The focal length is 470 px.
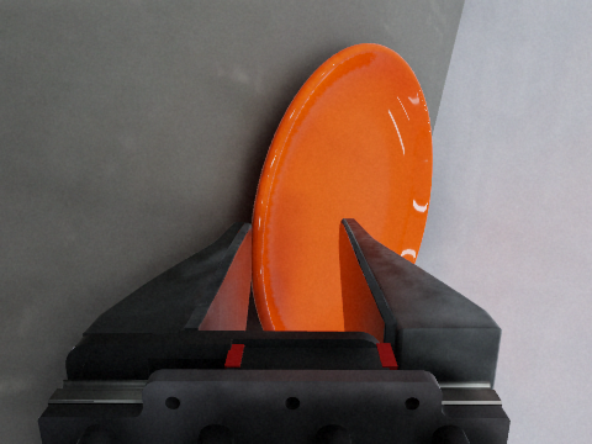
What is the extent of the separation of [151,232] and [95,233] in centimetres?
1.9

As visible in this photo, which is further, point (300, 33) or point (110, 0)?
point (300, 33)

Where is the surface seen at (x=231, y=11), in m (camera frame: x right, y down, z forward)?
(-0.022, -0.071, 0.159)

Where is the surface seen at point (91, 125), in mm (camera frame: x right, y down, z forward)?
(-55, -26, 128)

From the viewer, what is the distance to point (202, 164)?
0.16 m

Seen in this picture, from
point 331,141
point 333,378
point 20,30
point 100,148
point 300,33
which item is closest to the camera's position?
point 333,378

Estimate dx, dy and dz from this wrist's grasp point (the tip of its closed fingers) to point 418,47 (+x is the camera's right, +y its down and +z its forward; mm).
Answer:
(71, -113, 100)

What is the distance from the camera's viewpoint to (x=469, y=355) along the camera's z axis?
3.69 inches

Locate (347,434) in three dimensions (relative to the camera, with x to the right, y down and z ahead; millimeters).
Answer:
(9, 35, 78)

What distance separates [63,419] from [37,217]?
0.06 metres

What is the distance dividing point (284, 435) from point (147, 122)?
0.10 m

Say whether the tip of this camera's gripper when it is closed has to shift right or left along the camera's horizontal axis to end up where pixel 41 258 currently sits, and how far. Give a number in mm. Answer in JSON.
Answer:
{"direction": "left", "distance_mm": 67}

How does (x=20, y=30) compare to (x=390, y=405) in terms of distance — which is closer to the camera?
(x=390, y=405)

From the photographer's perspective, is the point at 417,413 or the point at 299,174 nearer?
the point at 417,413

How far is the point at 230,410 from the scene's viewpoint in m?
0.08

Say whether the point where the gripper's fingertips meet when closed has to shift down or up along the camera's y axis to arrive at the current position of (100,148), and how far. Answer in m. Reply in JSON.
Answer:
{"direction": "up", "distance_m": 0.033}

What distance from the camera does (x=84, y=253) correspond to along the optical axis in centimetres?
13.4

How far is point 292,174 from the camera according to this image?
7.59 inches

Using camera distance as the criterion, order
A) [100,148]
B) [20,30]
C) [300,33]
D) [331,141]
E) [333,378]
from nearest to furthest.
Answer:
[333,378], [20,30], [100,148], [300,33], [331,141]

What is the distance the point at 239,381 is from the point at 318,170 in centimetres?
14.0

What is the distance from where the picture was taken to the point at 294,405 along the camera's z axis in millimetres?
79

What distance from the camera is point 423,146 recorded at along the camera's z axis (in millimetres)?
264

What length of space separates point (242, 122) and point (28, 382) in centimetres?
10.6

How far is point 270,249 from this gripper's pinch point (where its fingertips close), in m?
0.02

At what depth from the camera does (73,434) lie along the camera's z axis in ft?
0.26

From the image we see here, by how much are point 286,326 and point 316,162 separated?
2.83 inches

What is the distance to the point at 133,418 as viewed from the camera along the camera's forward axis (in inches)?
3.11
